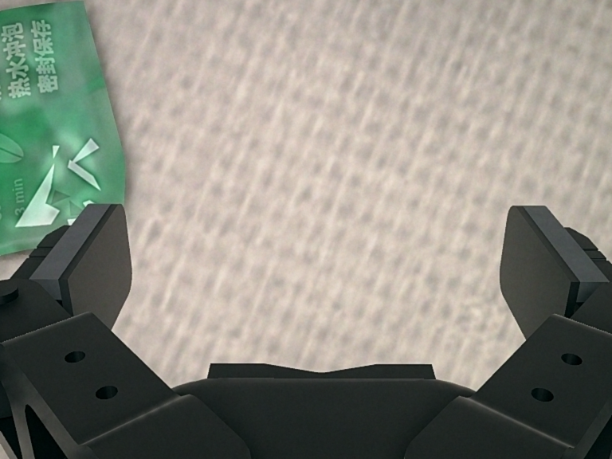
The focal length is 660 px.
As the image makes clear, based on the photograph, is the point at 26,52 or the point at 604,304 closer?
the point at 604,304

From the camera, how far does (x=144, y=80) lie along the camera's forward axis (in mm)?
248

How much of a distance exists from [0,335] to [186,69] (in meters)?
0.172

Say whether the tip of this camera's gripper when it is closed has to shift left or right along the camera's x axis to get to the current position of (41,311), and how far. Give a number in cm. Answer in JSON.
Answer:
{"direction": "left", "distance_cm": 4.3}

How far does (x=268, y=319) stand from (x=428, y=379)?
16.4 cm

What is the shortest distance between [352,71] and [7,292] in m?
0.178

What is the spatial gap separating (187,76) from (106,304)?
0.136 metres

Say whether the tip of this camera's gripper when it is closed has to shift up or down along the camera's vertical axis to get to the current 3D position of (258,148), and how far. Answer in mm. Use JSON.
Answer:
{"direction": "up", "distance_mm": 31}

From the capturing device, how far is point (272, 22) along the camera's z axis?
252 mm

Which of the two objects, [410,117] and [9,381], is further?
[410,117]

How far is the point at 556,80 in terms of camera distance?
0.850 ft

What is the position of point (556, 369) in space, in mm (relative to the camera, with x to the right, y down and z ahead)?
(30, 17, 80)

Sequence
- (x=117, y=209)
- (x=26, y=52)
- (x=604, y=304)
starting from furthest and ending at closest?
(x=26, y=52), (x=117, y=209), (x=604, y=304)

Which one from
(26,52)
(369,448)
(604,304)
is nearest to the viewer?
(369,448)

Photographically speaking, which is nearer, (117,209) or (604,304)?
(604,304)

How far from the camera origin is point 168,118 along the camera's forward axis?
24.9 cm

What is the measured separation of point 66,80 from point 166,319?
0.310ft

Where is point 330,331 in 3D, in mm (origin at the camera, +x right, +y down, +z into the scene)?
(9, 39, 251)

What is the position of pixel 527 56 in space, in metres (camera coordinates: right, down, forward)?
(0.087, -0.067, 0.259)

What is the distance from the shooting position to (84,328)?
3.46 inches

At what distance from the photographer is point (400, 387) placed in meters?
0.086

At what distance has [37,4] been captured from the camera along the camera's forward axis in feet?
0.808

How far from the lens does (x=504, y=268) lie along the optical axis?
149mm

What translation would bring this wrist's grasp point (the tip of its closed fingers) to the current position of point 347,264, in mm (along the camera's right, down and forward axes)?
(13, 13, 96)

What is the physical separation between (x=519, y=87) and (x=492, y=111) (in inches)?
0.57

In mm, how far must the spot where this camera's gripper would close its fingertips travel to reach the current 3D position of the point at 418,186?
108

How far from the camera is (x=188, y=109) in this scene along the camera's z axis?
24.9 cm
